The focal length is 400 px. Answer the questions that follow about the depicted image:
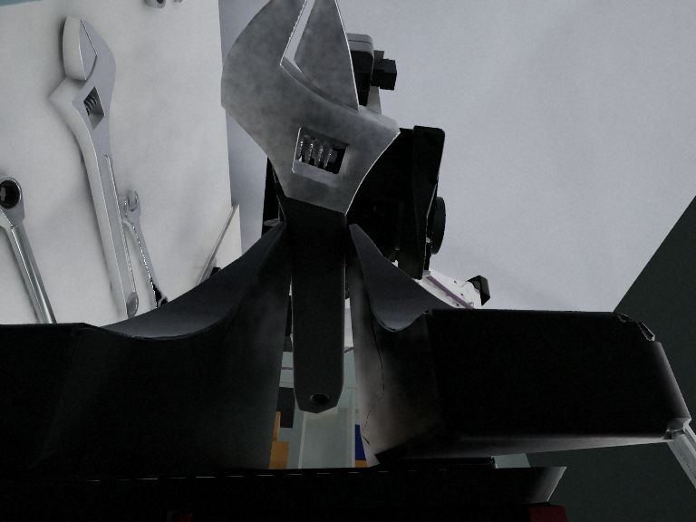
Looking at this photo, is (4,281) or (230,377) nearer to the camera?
(230,377)

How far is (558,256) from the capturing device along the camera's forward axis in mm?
904

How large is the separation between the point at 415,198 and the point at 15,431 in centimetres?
22.6

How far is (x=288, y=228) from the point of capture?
140 mm

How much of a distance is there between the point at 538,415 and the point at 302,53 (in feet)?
0.335

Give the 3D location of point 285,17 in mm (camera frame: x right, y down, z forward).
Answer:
(-15, -60, 99)

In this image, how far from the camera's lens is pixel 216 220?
0.676 meters

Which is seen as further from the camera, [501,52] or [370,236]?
[501,52]

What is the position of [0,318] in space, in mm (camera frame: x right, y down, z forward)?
(-203, 34, 235)

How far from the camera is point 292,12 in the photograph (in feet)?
0.324

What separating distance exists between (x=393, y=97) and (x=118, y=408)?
2.394 feet

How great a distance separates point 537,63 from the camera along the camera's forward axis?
666 millimetres

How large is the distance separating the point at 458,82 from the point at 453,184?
0.191 meters

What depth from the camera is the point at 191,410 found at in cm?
5.8

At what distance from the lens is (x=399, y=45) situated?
0.650 meters

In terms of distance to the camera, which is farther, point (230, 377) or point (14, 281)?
point (14, 281)

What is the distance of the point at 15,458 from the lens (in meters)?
0.029
